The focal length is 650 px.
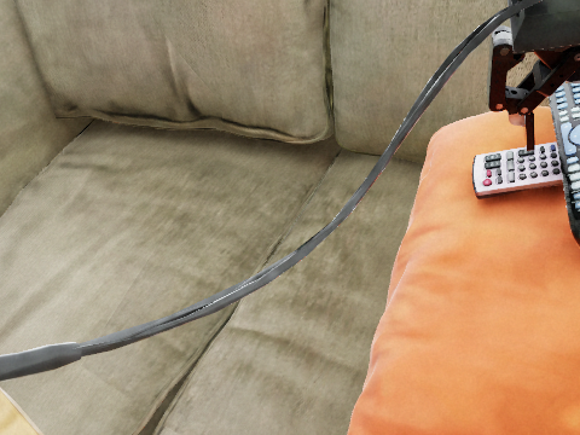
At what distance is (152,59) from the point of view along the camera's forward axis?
1009mm

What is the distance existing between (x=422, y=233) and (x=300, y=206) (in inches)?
15.09

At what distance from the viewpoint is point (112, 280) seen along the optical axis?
91.2cm

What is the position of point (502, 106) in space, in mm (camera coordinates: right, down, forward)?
(161, -84, 492)

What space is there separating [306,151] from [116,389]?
45.9 centimetres

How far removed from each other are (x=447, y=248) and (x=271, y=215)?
0.432 meters

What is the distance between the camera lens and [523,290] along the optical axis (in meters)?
0.478

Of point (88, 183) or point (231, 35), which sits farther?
point (88, 183)

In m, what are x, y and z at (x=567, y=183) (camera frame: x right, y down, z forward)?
(0.210, -0.026, 0.489)

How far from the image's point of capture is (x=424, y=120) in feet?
2.727

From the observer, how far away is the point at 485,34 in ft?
1.124

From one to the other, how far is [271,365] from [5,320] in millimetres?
419

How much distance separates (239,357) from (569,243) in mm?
413

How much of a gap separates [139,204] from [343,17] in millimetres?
424

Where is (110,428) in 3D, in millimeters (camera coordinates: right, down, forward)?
(-204, 240, 753)

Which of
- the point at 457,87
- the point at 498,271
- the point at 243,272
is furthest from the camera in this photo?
the point at 243,272

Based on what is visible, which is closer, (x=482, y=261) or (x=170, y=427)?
(x=482, y=261)

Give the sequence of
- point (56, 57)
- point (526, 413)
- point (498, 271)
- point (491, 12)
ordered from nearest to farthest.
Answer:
point (526, 413) → point (498, 271) → point (491, 12) → point (56, 57)

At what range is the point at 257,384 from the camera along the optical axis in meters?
0.733

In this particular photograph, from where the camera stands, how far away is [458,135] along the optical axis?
654 millimetres

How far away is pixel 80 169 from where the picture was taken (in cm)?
114.1

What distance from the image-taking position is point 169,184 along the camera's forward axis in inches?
40.90

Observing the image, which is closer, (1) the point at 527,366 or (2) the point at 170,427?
(1) the point at 527,366
